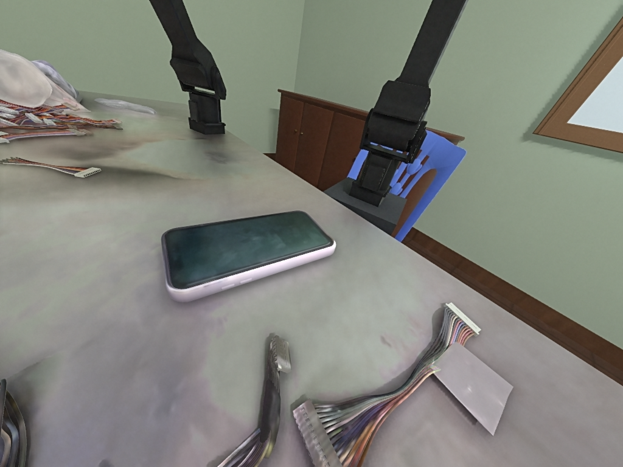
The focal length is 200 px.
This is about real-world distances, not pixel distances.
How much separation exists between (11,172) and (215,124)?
14.30 inches

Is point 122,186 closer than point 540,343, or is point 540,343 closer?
point 540,343

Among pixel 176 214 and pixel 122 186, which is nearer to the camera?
pixel 176 214

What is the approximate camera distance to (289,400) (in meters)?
0.110

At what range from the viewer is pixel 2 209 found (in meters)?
0.179

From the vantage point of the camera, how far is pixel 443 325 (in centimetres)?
16.3

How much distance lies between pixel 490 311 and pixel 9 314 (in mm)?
370

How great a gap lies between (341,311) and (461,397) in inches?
3.49

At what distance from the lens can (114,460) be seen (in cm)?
8.3

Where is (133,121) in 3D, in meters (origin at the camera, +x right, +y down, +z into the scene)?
(-0.426, -0.267, 0.470)

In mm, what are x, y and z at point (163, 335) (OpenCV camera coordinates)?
(-93, 65, 123)

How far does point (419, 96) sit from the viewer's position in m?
0.257

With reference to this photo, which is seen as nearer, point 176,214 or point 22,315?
point 22,315

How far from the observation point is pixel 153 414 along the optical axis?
0.096m

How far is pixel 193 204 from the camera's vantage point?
9.66 inches

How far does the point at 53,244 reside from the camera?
0.160 m

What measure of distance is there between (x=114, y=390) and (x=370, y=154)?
0.376 meters
